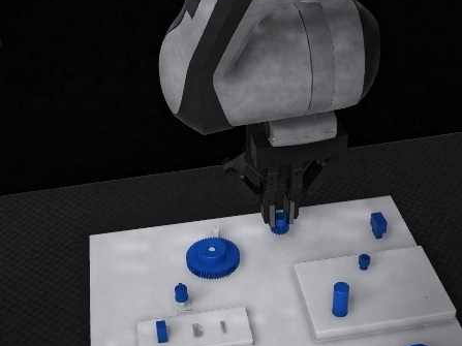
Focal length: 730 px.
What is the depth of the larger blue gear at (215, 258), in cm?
85.4
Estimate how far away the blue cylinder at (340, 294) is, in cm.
79.1
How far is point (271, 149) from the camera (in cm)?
68.9
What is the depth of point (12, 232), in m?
0.918
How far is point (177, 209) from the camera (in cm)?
94.3
